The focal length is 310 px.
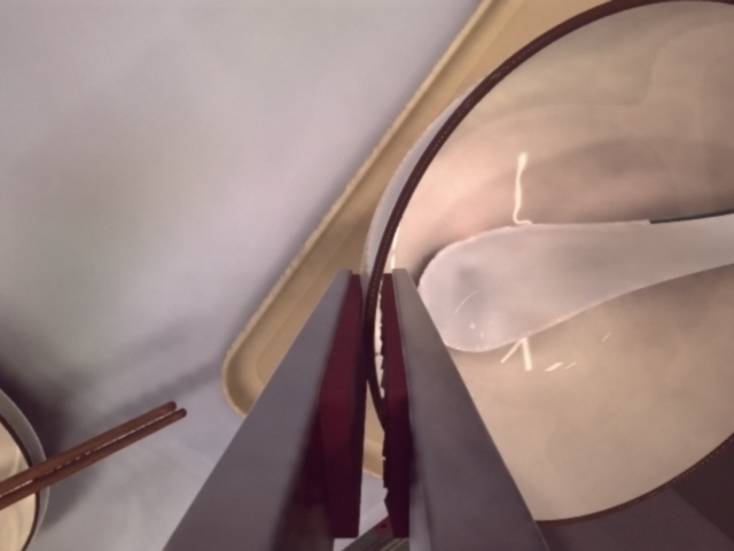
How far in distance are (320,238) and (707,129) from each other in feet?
0.462

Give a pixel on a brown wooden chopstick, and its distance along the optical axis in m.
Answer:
(149, 428), 0.149 m

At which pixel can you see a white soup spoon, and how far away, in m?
[540,292], 0.106 m

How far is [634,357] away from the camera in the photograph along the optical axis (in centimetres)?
10.7

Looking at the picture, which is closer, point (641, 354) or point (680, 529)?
point (641, 354)

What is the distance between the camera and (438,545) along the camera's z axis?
0.018 meters

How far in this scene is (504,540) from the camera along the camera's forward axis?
0.018 meters

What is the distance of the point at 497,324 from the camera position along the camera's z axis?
113 mm

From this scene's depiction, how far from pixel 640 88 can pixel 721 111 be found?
1.9 cm

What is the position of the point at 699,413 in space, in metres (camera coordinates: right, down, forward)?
(0.098, 0.041, 0.088)

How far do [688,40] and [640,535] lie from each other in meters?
0.419

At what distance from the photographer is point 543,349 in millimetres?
122

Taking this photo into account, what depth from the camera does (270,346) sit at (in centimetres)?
18.3

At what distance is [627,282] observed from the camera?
0.089m

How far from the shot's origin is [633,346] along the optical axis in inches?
4.27

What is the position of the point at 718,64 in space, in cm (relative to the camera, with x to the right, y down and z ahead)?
(7.3, -4.4, 6.2)

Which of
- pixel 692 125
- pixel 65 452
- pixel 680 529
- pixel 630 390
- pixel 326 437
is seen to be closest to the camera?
pixel 326 437

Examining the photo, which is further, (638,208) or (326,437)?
(638,208)

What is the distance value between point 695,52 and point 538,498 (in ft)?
0.363
